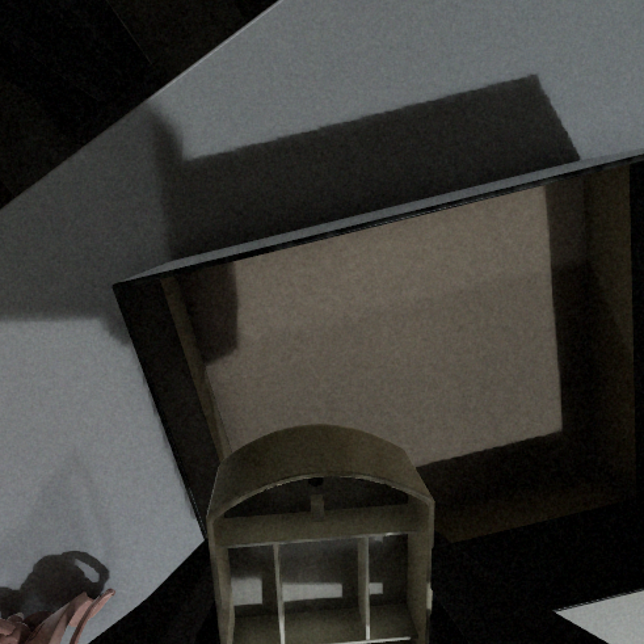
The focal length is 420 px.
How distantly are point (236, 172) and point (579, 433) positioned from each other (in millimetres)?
218

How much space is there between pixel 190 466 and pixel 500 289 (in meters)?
0.16

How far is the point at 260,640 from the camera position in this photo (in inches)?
3.79

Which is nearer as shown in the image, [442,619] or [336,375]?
[442,619]

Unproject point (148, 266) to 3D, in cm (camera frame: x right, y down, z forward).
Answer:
(-7.9, -2.5, 18.6)

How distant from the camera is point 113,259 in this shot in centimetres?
18.4

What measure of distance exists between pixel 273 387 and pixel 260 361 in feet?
0.05

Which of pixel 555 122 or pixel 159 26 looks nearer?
pixel 555 122

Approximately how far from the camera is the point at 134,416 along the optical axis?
0.664ft

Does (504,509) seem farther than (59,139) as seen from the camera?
No

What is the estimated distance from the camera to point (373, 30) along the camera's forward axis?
175 millimetres

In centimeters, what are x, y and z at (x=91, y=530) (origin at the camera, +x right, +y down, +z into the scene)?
(-12.4, 11.1, 21.4)

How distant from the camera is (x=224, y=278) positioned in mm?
190

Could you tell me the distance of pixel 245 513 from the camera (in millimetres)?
96

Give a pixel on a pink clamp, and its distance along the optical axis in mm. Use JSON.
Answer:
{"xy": [21, 643], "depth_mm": 201}

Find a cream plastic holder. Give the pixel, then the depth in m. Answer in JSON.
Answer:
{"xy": [341, 560], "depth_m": 0.102}

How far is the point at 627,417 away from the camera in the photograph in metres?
0.21

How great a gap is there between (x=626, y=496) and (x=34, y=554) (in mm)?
306

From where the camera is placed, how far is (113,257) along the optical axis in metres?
0.18
